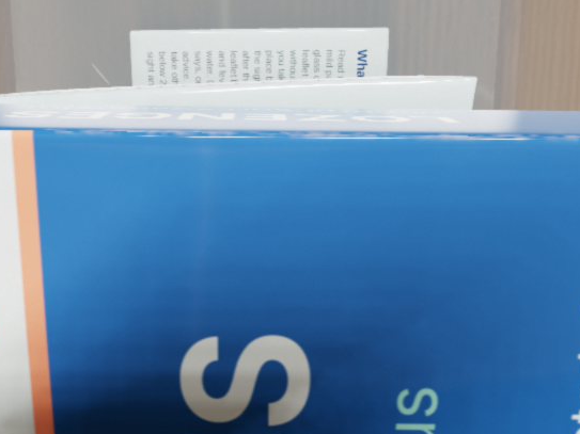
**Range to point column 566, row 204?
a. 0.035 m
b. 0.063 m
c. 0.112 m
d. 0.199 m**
b

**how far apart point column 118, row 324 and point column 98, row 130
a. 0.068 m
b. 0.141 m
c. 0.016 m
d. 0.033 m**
c

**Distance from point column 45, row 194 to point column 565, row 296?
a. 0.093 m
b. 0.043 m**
b

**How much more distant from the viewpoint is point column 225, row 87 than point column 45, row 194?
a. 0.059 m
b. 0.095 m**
a

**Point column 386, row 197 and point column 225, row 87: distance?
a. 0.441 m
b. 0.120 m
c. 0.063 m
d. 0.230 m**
c

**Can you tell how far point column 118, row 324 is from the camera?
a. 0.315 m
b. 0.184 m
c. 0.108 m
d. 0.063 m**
d

